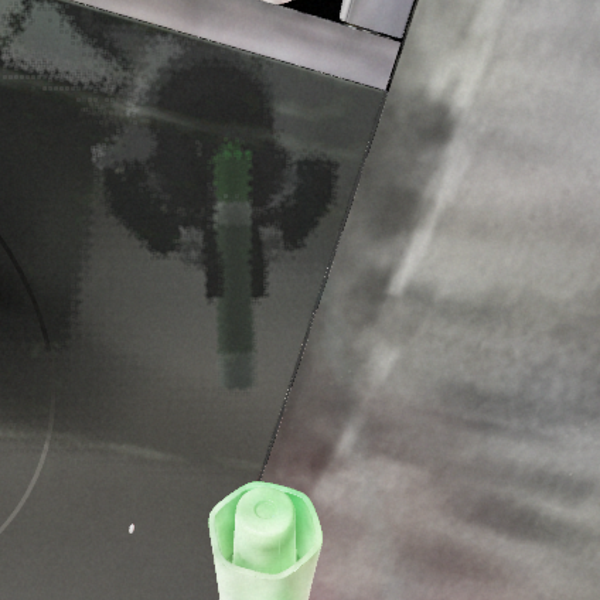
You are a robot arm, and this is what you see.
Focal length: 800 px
How far is the spot at (447,82) to the spot at (191,237), in mm? Digits only.
95
How far are the spot at (483,368) and the spot at (265,419) from each other, in mm? Digits only.
82
Are the camera and the spot at (447,82) separated by more than 100 millimetres?
yes
